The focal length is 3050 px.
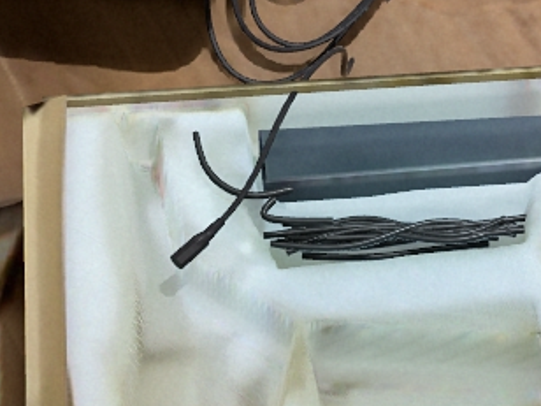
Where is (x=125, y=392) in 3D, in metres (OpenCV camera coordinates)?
(-0.079, 0.103, 1.658)

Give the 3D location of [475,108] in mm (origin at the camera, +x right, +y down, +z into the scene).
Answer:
(119, -55, 1773)

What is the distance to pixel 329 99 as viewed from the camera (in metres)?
1.762

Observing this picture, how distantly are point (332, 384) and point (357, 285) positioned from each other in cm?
5.6

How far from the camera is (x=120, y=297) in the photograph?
1685 millimetres

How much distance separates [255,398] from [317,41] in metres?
0.288

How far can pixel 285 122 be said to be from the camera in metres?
1.772

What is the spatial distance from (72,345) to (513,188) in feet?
0.889

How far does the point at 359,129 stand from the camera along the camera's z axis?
1.758 metres

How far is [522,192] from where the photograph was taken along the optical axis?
1.740 meters

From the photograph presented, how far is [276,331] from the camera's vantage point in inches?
66.57

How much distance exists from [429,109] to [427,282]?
0.419 ft

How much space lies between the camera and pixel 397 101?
1766 millimetres

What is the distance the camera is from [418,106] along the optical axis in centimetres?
176.9

